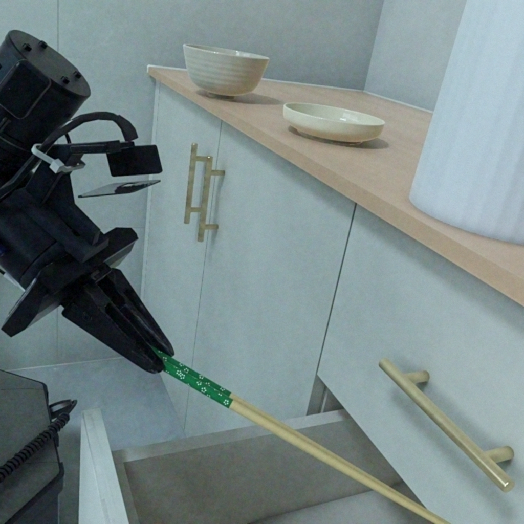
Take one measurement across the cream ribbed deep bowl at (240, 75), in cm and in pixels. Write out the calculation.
Physical size ~ 12.5 cm
Edges: (186, 67), (260, 80)
Size in pixels = sqrt((260 - 186)**2 + (80 - 67)**2) = 75 px
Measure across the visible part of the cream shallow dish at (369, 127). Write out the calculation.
Physical size ~ 13.1 cm
Edges: (283, 116), (381, 132)
Size in pixels = sqrt((381 - 283)**2 + (132 - 116)**2) = 99 px
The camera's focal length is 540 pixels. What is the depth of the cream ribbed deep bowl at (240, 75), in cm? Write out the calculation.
Depth = focal length * physical size / size in pixels = 540 * 12.5 / 75 = 90.0 cm
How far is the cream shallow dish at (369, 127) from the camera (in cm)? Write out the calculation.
Depth = focal length * physical size / size in pixels = 540 * 13.1 / 99 = 71.5 cm
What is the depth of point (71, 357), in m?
1.47
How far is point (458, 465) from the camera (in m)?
0.45
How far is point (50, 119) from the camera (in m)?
0.33
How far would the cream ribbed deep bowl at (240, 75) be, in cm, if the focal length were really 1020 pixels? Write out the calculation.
Depth = focal length * physical size / size in pixels = 1020 * 12.5 / 75 = 170.0 cm
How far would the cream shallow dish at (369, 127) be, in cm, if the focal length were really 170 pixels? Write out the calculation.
Depth = focal length * physical size / size in pixels = 170 * 13.1 / 99 = 22.5 cm
